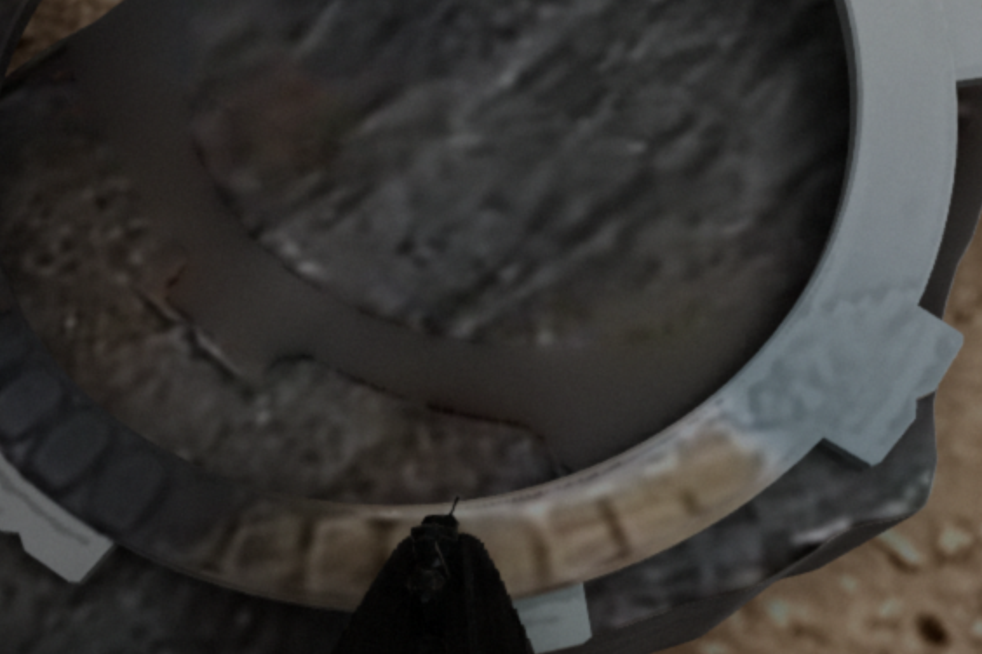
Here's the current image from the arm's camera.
The sideways correction needed to align the end effector with the broken clutch plate at (895, 49) is 44 mm right.
From the fingertips, the distance to point (533, 159) comes to 49 mm.
Looking down the gripper's axis, the fingertips are behind the broken clutch plate at (895, 49) by 44 mm.
